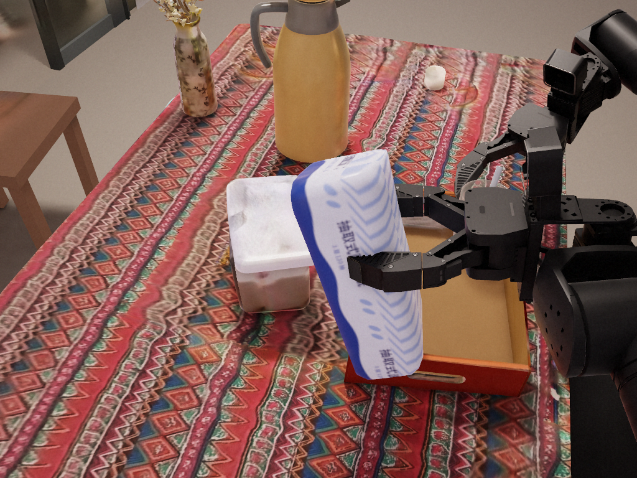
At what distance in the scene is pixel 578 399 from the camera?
123.2cm

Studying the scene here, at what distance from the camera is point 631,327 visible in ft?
1.53

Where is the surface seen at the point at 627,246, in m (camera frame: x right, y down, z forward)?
(0.270, 0.006, 0.530)

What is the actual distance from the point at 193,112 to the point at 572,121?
2.280 feet

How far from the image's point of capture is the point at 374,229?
1.818ft

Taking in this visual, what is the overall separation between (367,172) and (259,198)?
1.126 feet

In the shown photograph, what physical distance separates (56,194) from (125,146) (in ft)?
1.13

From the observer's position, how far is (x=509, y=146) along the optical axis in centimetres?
89.2

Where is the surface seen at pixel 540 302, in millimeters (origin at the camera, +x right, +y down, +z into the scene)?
(195, 56, 534)

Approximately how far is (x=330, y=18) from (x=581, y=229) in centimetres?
55.4

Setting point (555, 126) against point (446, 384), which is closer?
point (446, 384)

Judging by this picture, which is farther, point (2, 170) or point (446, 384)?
point (2, 170)

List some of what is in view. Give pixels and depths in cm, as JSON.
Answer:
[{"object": "yellow blossom branches", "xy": [174, 15], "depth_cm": 103.8}, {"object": "blue white tissue pack", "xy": [332, 213], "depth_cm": 53.9}, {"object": "yellow thermos jug", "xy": [297, 60], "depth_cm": 97.3}, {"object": "floral vase", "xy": [185, 48], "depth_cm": 110.6}]

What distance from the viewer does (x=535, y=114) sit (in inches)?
34.76

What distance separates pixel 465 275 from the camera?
2.971 feet

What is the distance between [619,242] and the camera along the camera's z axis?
53.9cm

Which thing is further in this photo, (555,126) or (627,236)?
(555,126)

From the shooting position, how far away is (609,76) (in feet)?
2.91
